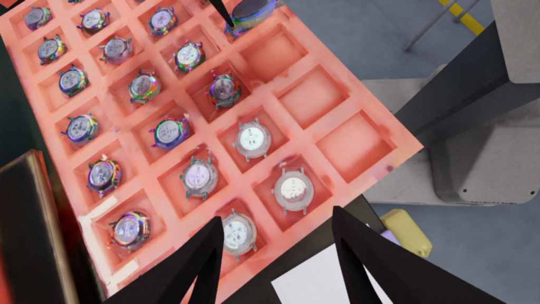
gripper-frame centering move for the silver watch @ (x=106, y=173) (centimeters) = left by 20.2, down by 6.2
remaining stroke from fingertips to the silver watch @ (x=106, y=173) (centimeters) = 14.2
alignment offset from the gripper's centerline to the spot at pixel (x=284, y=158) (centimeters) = right by 1.3, down by 3.5
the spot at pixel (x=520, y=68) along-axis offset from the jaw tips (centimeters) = 25.8
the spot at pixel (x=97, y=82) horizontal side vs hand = left
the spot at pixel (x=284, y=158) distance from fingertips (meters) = 0.137
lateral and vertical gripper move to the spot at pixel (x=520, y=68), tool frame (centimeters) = right by 36.2, up by 4.6
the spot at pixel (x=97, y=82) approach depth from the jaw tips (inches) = 9.0
